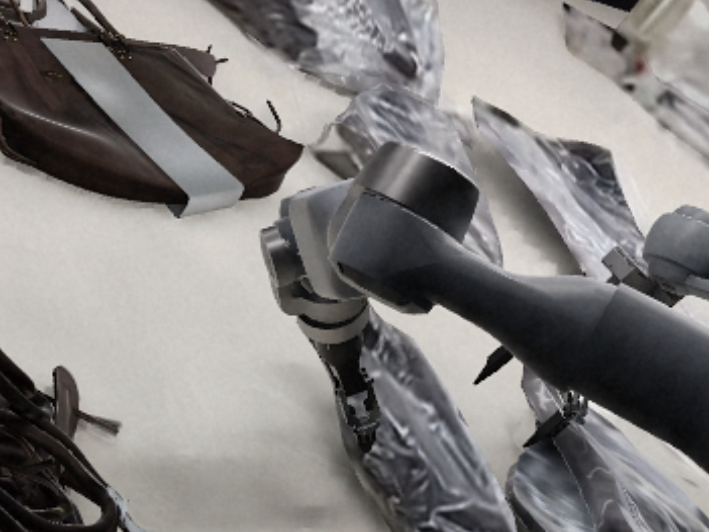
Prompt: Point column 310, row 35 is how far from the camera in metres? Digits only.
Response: 2.82

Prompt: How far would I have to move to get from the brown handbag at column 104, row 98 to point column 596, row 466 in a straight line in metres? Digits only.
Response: 0.81

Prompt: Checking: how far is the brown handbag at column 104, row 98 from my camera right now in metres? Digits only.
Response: 2.30

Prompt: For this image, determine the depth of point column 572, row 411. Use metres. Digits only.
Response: 2.01

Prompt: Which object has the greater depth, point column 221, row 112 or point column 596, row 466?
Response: point column 221, row 112

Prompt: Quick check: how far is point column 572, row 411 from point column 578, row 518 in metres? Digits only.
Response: 0.13

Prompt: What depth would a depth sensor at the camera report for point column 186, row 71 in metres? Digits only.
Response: 2.49

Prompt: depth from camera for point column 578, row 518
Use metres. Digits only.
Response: 2.04

